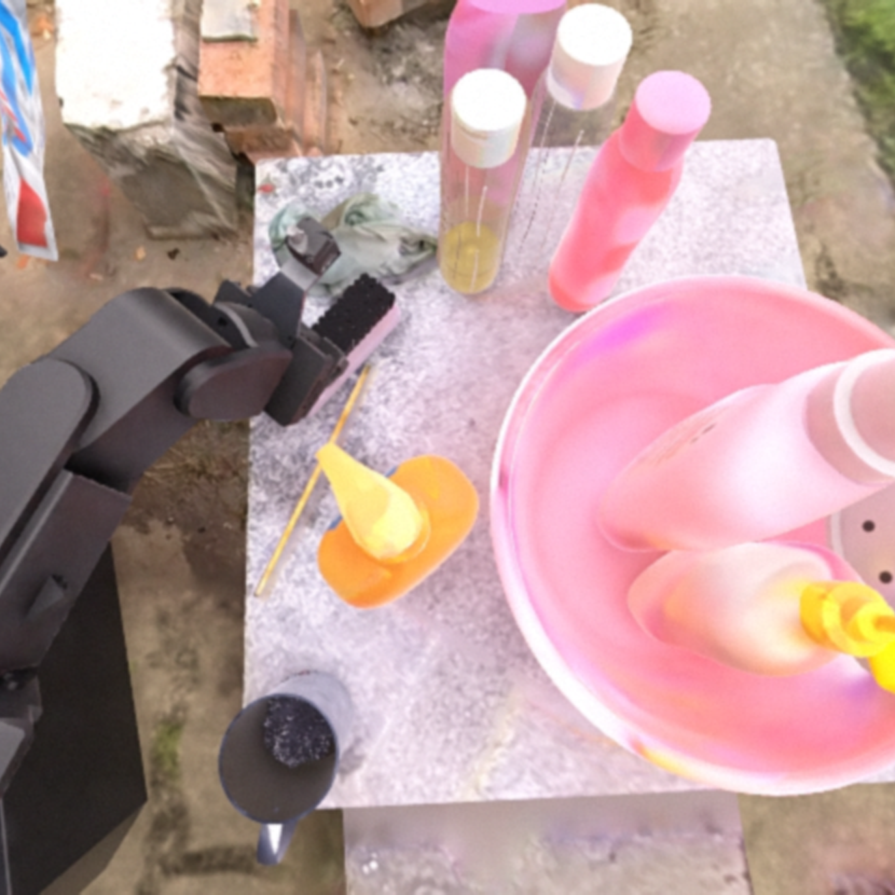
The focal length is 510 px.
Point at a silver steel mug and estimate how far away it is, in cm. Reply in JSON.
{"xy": [284, 791], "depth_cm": 37.7}
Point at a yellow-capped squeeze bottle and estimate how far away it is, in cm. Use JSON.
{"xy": [813, 601], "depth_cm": 26.2}
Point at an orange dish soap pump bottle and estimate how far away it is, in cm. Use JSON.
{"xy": [398, 539], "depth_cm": 20.4}
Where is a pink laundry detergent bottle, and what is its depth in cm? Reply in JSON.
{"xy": [720, 485], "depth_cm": 28.0}
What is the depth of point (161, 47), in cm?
67.4
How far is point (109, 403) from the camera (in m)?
0.266
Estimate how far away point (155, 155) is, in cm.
65.2
